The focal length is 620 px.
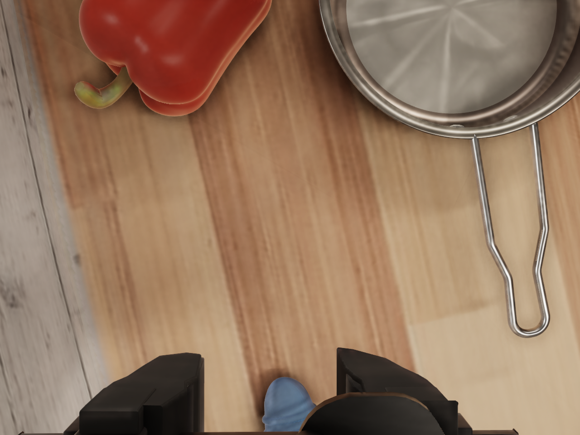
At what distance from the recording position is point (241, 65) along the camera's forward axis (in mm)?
224

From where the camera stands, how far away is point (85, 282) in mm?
224

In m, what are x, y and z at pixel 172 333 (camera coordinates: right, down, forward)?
(-0.043, 0.042, 0.225)

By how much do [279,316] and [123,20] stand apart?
11.3cm

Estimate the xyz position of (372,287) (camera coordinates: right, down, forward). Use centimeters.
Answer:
(3.0, 2.6, 22.5)

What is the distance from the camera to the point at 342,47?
0.196 metres

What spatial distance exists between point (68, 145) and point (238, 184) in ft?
0.207

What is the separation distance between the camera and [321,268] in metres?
0.225

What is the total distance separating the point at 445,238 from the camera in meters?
0.225

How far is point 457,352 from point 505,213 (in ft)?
0.178

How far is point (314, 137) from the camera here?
224 millimetres

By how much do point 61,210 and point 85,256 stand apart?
1.9 centimetres

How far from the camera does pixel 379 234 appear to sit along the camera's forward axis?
225 millimetres

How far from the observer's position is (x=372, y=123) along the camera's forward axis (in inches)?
8.84
